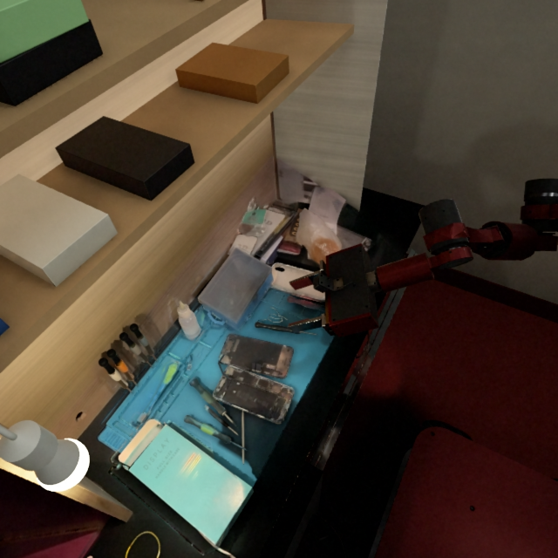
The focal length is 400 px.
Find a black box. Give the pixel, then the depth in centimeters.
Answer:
(146,176), 46.8 centimeters

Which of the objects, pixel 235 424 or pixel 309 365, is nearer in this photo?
pixel 235 424

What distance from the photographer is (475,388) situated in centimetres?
157.5

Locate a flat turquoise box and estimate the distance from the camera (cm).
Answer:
(200,474), 70.0 cm

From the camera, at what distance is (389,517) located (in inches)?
40.92

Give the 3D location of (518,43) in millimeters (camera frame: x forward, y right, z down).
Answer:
(1121, 666, -657)

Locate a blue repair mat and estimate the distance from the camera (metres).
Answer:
(188, 398), 0.824 metres

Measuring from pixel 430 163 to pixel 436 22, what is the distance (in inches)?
18.56

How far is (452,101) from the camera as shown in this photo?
4.322 feet

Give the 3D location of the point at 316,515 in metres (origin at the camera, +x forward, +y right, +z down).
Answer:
(1.142, 0.105, 0.672)

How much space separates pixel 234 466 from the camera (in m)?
0.738

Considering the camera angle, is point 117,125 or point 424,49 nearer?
point 117,125

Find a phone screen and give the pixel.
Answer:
(237,348)

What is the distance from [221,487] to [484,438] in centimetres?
116.4

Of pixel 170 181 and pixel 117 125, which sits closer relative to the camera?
pixel 170 181

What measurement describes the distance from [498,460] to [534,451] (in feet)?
1.459

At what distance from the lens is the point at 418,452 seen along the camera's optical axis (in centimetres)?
113.4

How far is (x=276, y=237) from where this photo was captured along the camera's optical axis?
1081mm

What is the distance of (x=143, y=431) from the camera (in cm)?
77.7

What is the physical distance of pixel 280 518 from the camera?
87.8 cm

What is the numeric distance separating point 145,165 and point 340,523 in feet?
4.287
